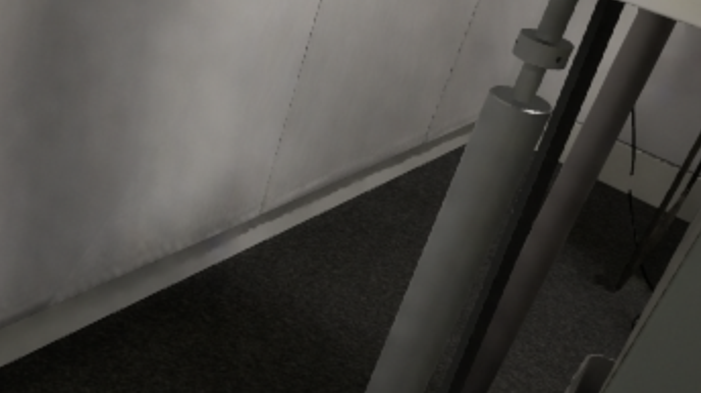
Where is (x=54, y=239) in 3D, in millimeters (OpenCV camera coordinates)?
(-350, 49, 1009)

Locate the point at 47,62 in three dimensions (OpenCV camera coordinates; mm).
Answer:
(-305, -137, 875)

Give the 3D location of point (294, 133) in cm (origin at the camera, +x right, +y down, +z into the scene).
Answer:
(-9.1, -9.8, 141.4)

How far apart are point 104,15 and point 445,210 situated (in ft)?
1.68

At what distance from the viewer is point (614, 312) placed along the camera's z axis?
70.60 inches

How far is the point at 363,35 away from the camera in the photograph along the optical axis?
1460 millimetres

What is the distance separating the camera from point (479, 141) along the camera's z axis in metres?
0.54

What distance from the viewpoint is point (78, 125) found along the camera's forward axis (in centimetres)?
95.8

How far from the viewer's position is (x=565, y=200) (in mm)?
1012

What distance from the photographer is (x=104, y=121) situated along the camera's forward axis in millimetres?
995

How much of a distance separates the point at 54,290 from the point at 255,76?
0.41 meters

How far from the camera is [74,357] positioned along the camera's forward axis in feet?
3.87

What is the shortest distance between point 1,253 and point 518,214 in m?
0.55

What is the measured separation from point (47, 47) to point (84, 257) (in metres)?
0.31

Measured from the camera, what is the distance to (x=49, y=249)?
1.01 metres

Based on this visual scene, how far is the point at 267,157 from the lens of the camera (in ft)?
4.51
